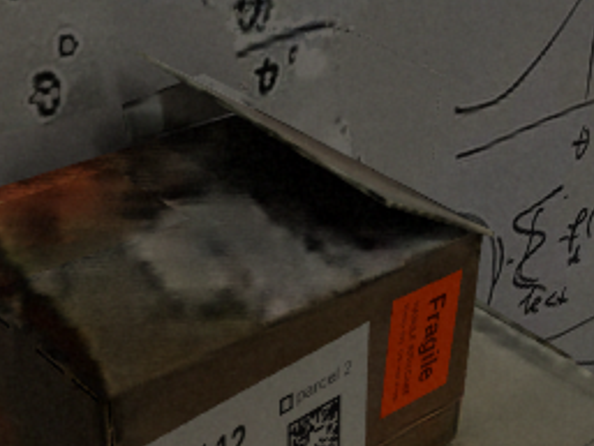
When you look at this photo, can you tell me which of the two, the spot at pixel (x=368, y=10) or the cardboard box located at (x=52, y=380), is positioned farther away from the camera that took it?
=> the spot at pixel (x=368, y=10)
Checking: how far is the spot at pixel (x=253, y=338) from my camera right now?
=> Maybe 0.586 m.
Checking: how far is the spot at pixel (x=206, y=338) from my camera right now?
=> Depth: 0.578 m.
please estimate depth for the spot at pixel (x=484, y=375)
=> Around 0.817 m.
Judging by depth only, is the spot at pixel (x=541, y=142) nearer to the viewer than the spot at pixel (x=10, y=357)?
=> No
